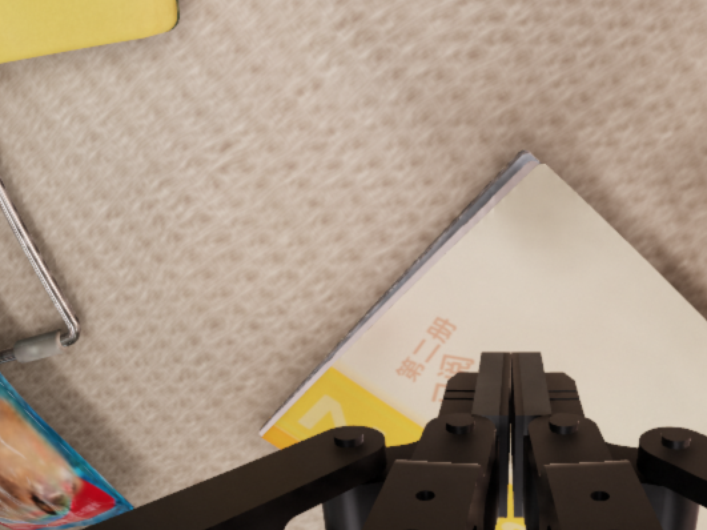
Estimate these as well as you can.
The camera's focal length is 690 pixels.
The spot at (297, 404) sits 10.0 inches from the camera.
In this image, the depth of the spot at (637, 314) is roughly 8.6 inches.
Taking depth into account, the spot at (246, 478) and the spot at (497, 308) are 5.5 inches apart.
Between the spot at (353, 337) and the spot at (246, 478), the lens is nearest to the spot at (246, 478).
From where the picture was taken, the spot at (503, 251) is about 8.4 inches away.
